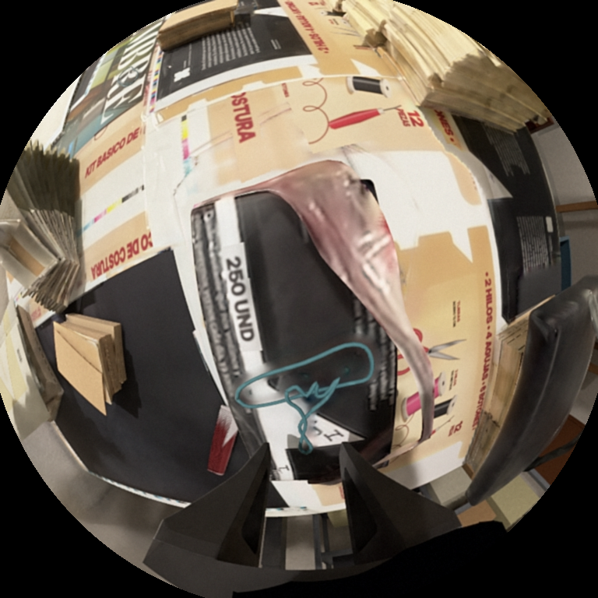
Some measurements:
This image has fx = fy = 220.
Distance and direction, both horizontal and vertical, from the gripper's aim to the point at [245, 126]? -> Left 5.2 centimetres, then up 22.8 centimetres
Estimate how much forward motion is left before the fingertips come level with the point at [450, 371]. -> 8.4 centimetres
Estimate how far the teal looped bands near [330, 390] sits to the left or right of the gripper tips. -> Right 1.4 centimetres
